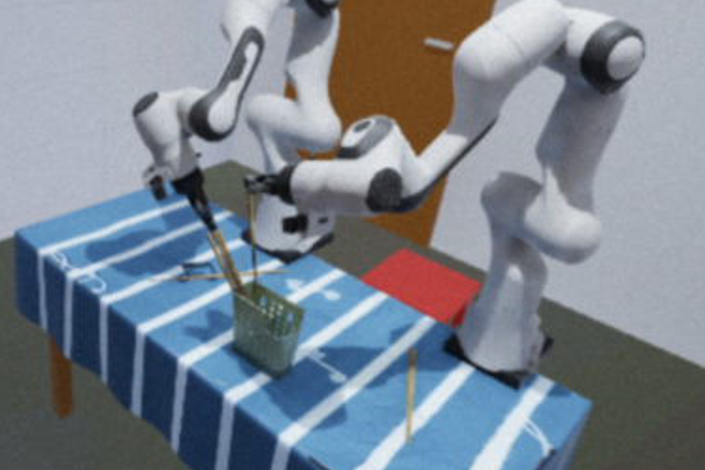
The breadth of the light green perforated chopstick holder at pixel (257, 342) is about 14 cm.
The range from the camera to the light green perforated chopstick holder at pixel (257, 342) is 123 cm.
